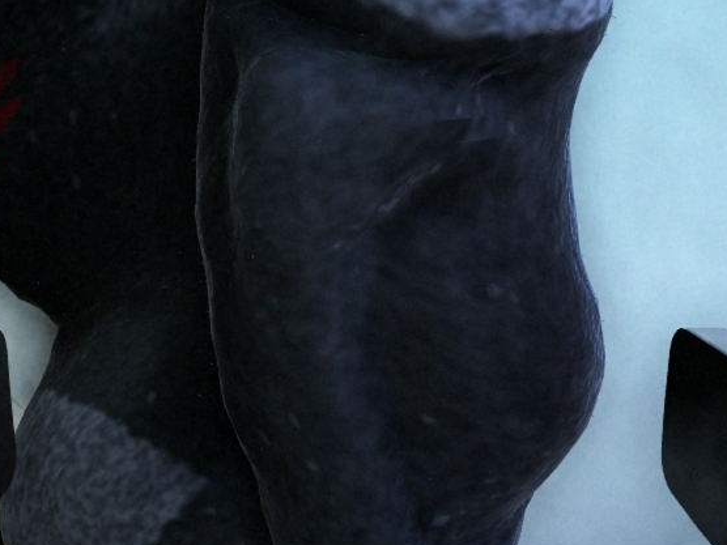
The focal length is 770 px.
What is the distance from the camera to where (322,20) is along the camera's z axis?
0.288 feet

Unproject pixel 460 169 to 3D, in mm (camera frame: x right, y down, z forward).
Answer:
(11, -12, 91)

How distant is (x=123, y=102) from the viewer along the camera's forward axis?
120mm

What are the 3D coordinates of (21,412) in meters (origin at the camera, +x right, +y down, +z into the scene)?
(-0.143, 0.059, 0.322)

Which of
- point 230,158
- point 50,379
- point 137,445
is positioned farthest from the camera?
point 50,379

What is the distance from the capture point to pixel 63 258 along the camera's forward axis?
0.129 m

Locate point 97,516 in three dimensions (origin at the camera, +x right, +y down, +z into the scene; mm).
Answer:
(-39, 36, 113)

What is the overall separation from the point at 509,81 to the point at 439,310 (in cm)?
2.9

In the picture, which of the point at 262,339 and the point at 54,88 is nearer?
the point at 262,339

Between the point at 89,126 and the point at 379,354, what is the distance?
62mm

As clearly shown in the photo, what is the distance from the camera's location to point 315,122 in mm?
79

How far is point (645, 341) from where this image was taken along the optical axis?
0.149 metres

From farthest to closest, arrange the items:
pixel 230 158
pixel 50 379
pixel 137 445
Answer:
pixel 50 379 → pixel 137 445 → pixel 230 158

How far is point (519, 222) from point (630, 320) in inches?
2.36

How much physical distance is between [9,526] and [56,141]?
0.212 feet

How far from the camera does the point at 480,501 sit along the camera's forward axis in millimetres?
107

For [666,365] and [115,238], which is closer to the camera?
[115,238]

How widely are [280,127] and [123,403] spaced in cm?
5.6

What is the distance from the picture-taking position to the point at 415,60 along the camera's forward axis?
0.086m

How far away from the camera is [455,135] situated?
3.40 inches

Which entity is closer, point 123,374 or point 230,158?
point 230,158

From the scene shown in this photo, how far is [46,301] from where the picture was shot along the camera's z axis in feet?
0.442
